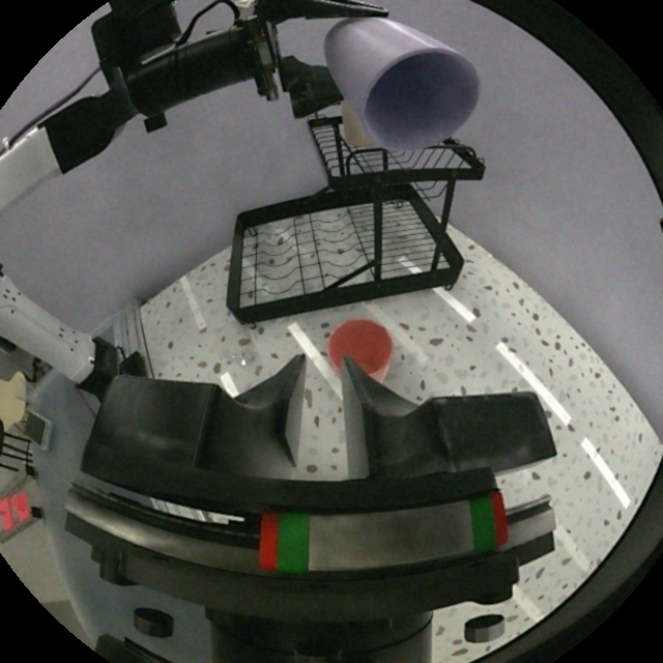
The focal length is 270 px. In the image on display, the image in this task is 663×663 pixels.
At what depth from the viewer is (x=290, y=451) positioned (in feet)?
0.299

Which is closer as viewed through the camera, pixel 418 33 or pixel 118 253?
pixel 418 33

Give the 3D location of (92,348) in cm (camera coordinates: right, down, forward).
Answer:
(-35.8, 2.6, 30.2)

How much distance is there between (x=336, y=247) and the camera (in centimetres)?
56.4

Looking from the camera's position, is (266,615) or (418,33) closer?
(266,615)

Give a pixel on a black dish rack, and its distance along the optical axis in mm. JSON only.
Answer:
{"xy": [370, 193], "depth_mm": 571}

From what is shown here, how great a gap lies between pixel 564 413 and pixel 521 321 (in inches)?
7.28

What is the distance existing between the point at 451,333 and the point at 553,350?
209mm

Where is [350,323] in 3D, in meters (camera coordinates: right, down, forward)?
(0.024, -0.010, 0.342)

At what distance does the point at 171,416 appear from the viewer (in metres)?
0.031

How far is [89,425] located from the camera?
1.329 ft

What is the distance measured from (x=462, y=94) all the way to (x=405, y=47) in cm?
6.2

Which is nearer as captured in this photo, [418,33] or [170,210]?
[418,33]

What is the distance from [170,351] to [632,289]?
0.860 metres

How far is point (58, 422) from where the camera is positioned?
41.2 cm

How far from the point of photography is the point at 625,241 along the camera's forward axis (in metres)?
0.235

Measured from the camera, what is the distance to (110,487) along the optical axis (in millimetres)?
336

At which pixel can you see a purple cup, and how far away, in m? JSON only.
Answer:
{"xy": [403, 108], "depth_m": 0.148}

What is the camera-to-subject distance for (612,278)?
0.286 m
